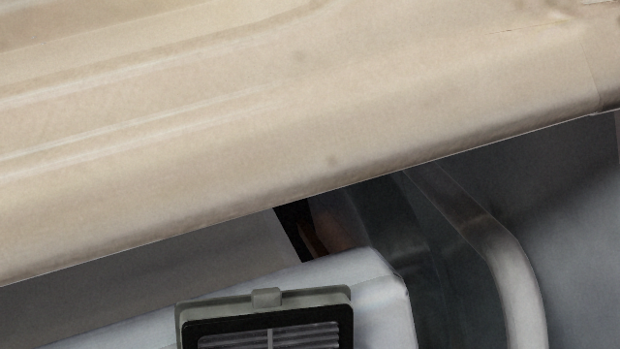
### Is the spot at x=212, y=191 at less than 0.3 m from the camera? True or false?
True.

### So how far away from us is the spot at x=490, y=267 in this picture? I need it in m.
Its depth is about 0.262 m.

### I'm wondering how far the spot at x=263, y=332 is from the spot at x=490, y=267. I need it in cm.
Estimated: 14.3 cm.

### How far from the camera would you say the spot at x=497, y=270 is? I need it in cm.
The camera is 25.7 cm from the spot at x=497, y=270.

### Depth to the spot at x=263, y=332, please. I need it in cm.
Approximately 15.4 cm.

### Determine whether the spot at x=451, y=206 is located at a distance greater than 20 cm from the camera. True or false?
True.

